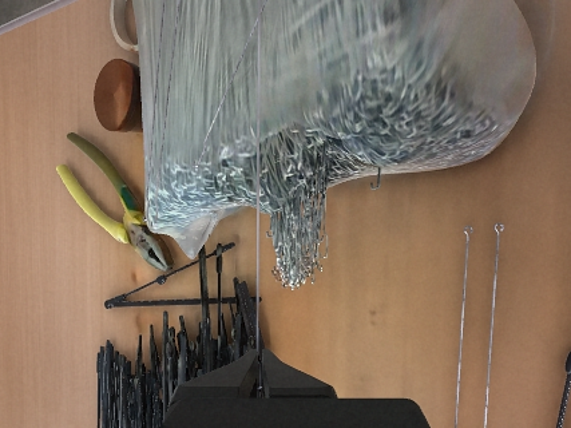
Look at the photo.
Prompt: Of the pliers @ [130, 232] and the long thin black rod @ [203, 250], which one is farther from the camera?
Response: pliers

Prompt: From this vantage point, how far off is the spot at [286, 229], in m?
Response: 0.224

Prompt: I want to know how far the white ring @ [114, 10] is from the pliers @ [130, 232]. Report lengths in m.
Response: 0.202

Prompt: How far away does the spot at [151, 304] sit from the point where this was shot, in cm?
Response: 38.3

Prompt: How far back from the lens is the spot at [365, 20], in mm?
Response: 187

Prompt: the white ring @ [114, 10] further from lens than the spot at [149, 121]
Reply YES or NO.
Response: YES

